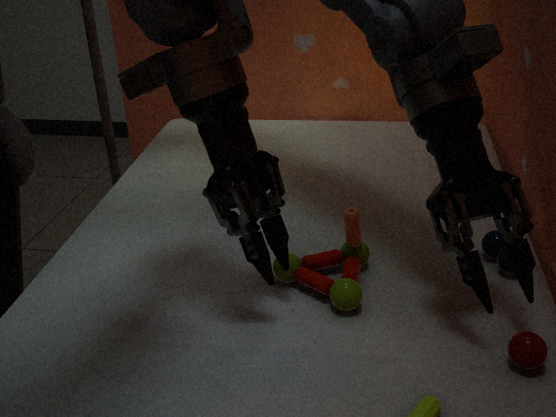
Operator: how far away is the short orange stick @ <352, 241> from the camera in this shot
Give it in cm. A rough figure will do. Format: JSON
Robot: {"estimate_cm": 73}
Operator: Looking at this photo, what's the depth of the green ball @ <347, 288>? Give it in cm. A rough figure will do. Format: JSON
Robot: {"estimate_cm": 67}
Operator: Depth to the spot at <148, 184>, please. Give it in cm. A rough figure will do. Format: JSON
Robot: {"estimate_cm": 99}
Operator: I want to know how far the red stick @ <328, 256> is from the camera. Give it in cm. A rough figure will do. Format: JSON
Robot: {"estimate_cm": 74}
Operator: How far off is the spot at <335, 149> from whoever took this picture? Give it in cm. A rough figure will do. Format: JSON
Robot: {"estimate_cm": 108}
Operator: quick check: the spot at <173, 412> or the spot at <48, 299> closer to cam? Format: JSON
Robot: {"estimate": "spot at <173, 412>"}
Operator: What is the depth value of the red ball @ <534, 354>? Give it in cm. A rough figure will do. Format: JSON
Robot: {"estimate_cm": 58}
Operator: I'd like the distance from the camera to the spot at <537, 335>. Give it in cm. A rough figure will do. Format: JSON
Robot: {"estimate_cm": 59}
